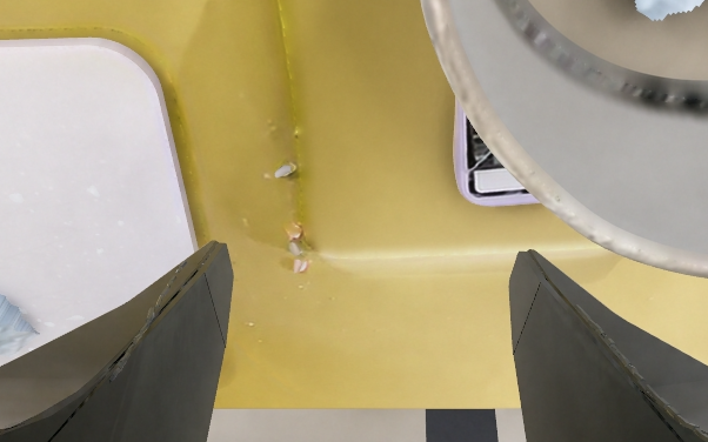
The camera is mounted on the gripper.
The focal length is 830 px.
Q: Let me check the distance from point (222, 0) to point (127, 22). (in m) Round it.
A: 0.04 metres
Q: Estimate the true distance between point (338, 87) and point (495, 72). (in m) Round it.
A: 0.12 metres
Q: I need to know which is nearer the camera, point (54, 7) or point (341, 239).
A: point (54, 7)
